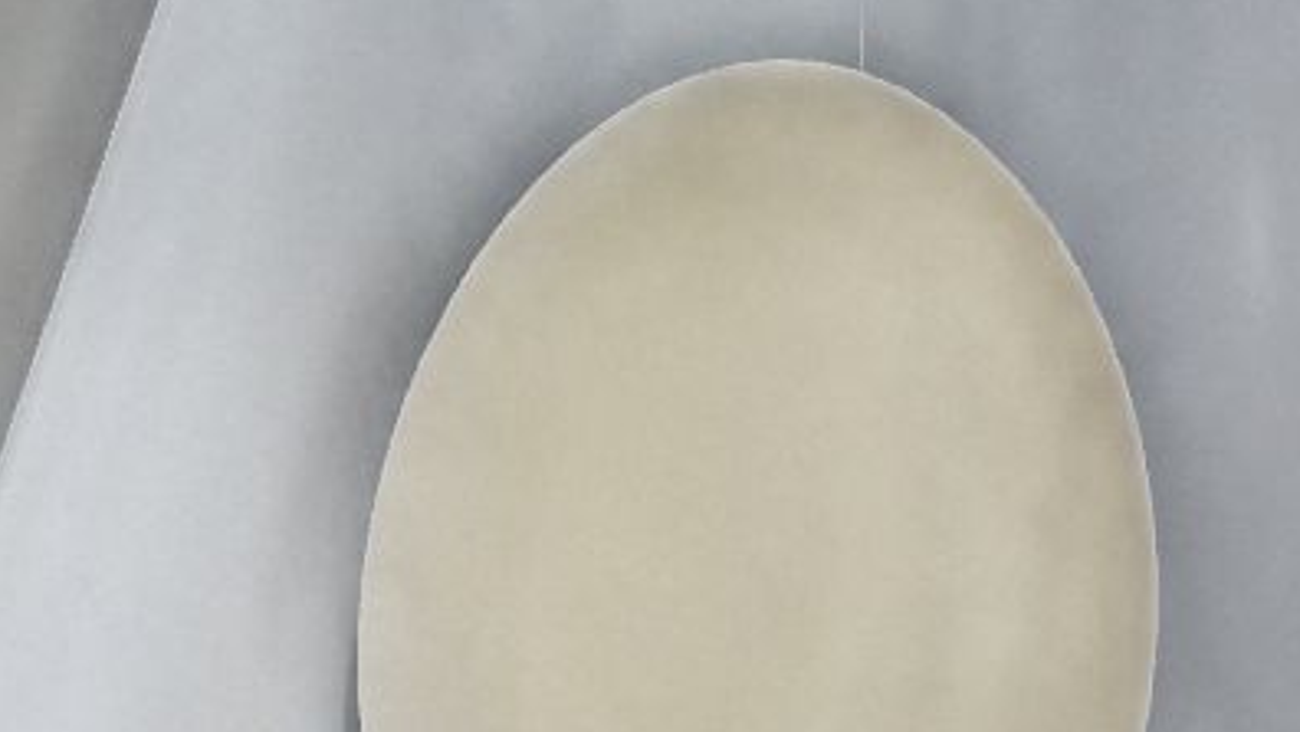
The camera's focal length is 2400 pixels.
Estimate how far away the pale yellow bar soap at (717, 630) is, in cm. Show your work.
Physical span ≈ 5.4 cm
Opposite edges: (357, 630), (1158, 630)
Span in pixels = 1158 - 357 = 801 px
Distance = focal length · physical span / span in pixels = 2400 · 5.4 / 801 = 16.2 cm
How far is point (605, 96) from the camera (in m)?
0.193
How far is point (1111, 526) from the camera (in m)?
0.155
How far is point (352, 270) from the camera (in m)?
0.187
